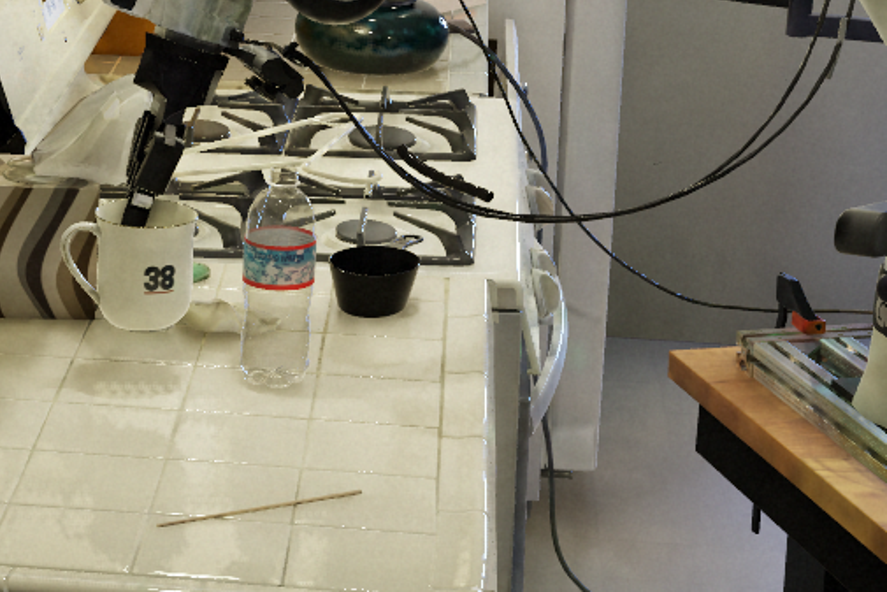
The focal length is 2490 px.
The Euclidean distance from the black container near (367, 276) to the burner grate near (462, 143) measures 2.0 ft.
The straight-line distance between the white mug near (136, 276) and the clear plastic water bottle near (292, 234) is 0.5 ft.
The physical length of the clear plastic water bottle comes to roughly 0.6 ft.
